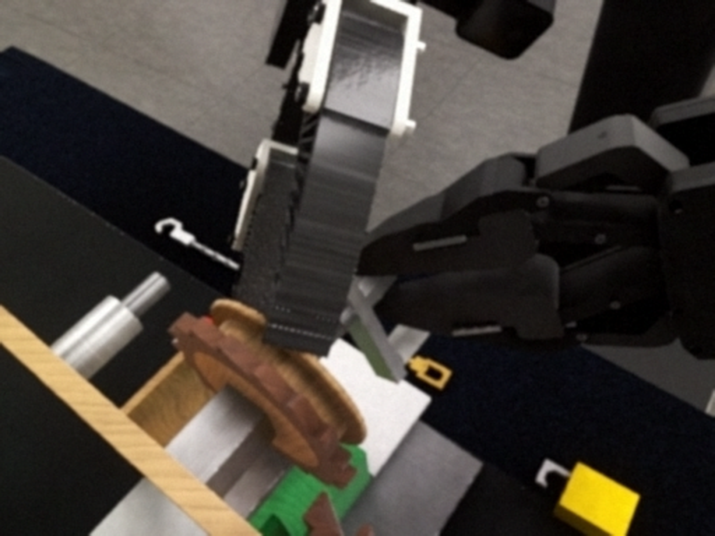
Query: What is the depth value of the wheel at (x=321, y=423)?
a: 31.5 cm
b: 21.7 cm
Result: b: 21.7 cm
Query: What is the depth value of point (x=448, y=95)?
a: 92.0 cm
b: 185.1 cm
c: 64.8 cm
d: 130.5 cm
Result: b: 185.1 cm
Query: What is the depth value of point (x=545, y=277)?
a: 25.5 cm
b: 6.1 cm
c: 15.9 cm
d: 9.9 cm
Result: a: 25.5 cm
Query: What is the depth value of the chain at (x=178, y=235)?
a: 87.2 cm
b: 61.1 cm
c: 42.9 cm
d: 30.0 cm
Result: b: 61.1 cm
